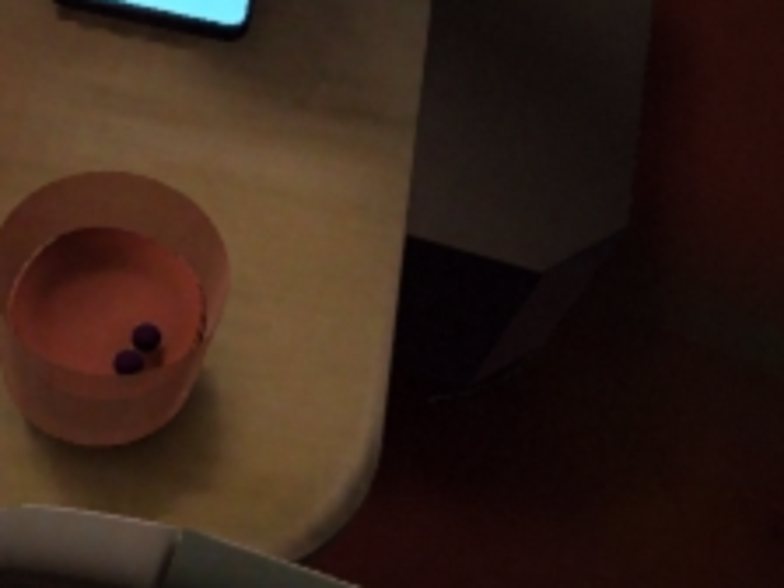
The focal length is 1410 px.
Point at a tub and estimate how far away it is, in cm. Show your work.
Position in the image: (131, 407)
Edges: (110, 172), (110, 444)
Size in pixels = 444 - 172 = 272 px
True size: about 8.4 cm
Distance = focal length * true size / size in pixels = 1410 * 8.4 / 272 = 43.5 cm
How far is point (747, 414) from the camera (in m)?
1.33
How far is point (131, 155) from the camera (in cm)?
49.3
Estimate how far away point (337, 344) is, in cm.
48.3
